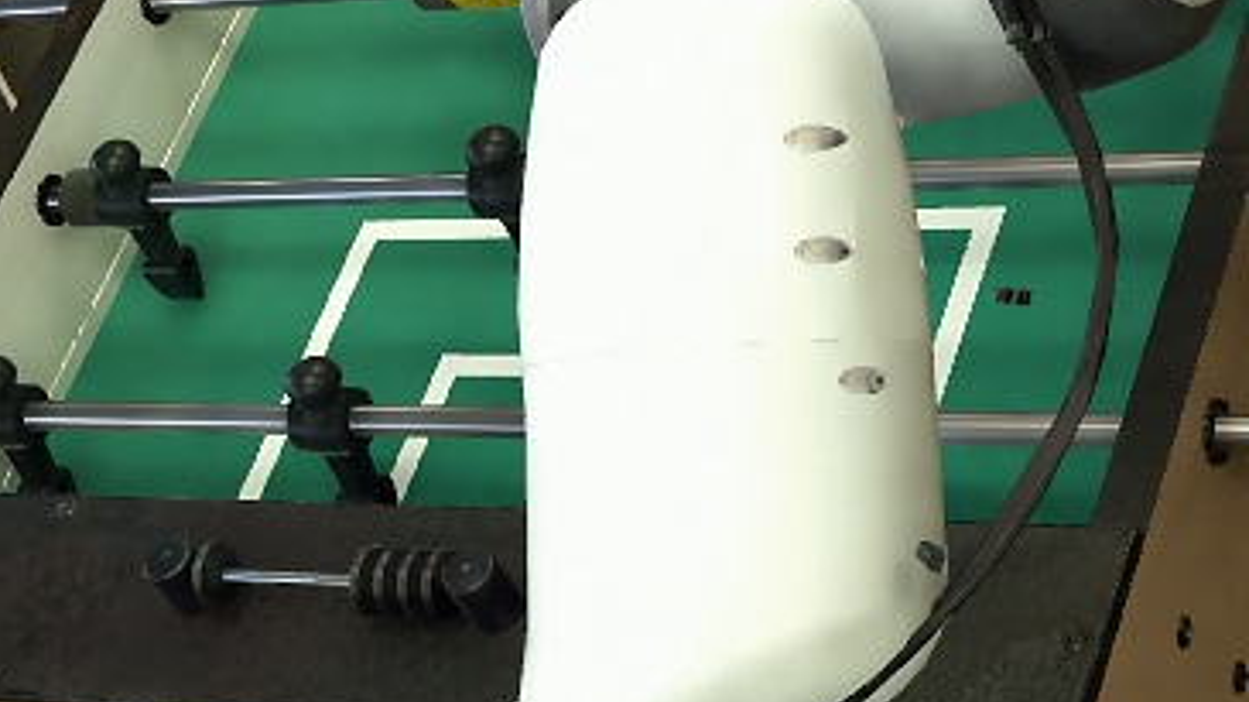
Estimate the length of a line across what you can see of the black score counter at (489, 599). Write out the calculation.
Actual size ≈ 3.9 cm
Edges: (458, 555), (509, 627)
Size in the image = sqrt((509 - 458)^2 + (627 - 555)^2) = 88 px
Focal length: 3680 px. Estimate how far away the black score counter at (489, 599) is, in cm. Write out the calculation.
Distance = focal length * actual size / size in the image = 3680 * 3.9 / 88 = 163.1 cm
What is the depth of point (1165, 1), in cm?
97.9
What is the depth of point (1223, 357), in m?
1.564
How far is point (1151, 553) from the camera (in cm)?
149.9
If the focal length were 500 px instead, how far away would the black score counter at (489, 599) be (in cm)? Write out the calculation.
Distance = focal length * actual size / size in the image = 500 * 3.9 / 88 = 22.2 cm
